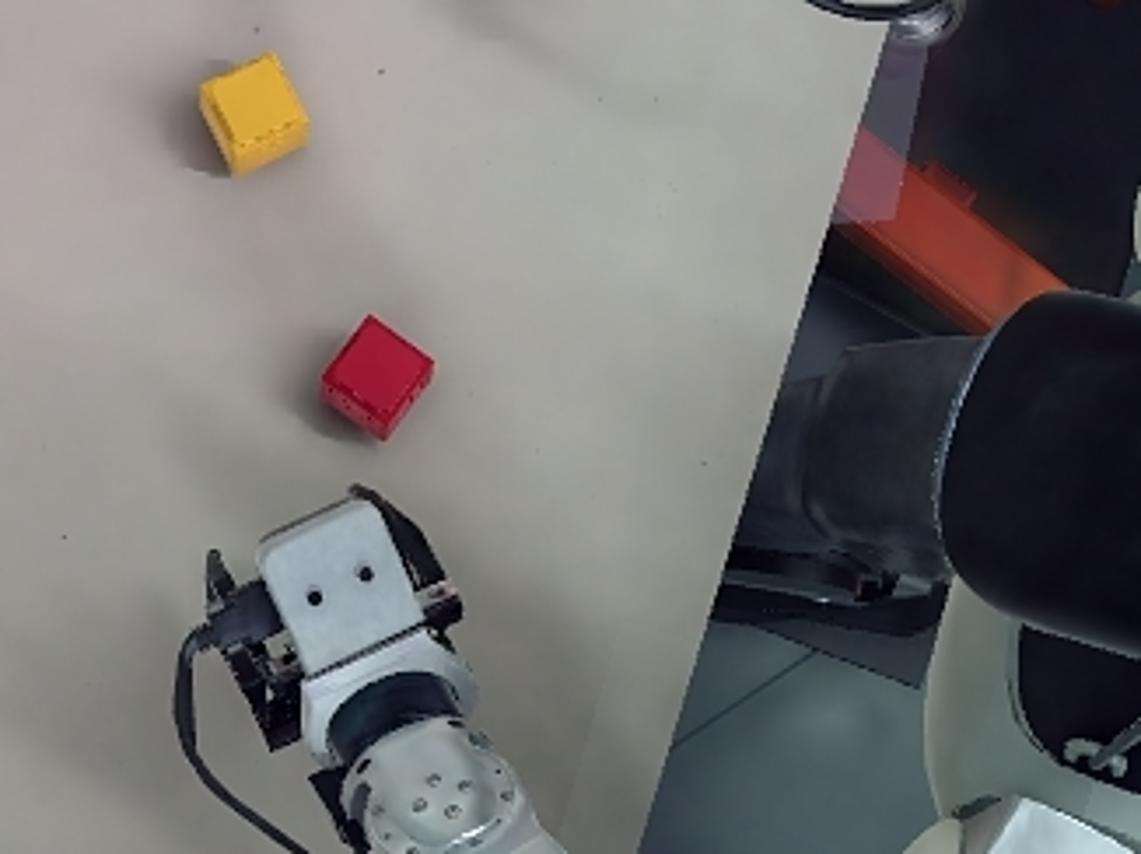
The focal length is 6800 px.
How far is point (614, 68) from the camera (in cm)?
268.4
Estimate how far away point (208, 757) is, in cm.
263.6
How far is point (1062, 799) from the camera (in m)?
2.364
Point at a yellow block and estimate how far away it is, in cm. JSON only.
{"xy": [250, 103], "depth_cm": 262.8}
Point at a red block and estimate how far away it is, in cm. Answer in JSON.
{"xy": [376, 393], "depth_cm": 261.6}
